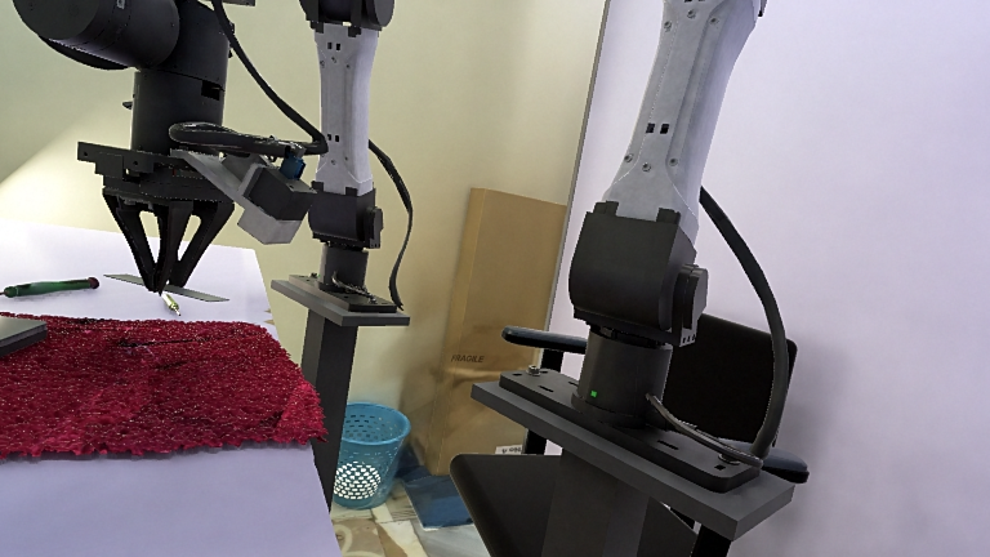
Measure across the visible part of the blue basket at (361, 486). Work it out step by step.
Real span ≈ 34.5 cm
Edges: (365, 505), (380, 405)
Span in pixels = sqrt((380 - 365)^2 + (505 - 405)^2) = 101 px
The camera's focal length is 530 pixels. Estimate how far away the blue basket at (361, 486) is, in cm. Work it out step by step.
Depth = focal length * real span / span in pixels = 530 * 34.5 / 101 = 181.0 cm
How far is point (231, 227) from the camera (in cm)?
159.5
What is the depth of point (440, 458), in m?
2.075
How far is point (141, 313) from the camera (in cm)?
52.1
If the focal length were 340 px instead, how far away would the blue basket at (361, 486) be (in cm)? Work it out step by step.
Depth = focal length * real span / span in pixels = 340 * 34.5 / 101 = 116.1 cm
